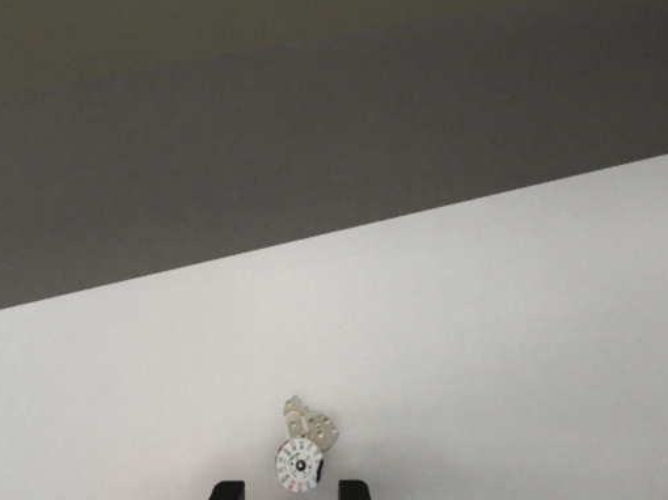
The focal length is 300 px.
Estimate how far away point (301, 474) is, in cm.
10.6
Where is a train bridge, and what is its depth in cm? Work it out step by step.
Pixel: (324, 439)
Edge pixels: (284, 415), (335, 442)
Size in pixels = sqrt((335 - 284)^2 + (442 - 415)^2) = 58 px
True size: about 2.1 cm
Distance = focal length * true size / size in pixels = 300 * 2.1 / 58 = 10.9 cm
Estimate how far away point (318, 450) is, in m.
0.11
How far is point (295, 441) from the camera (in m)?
0.11
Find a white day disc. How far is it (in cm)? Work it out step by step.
Pixel: (295, 458)
Edge pixels: (275, 464), (323, 464)
Size in pixels = 323 - 275 = 48 px
True size: about 1.7 cm
Distance = focal length * true size / size in pixels = 300 * 1.7 / 48 = 10.6 cm
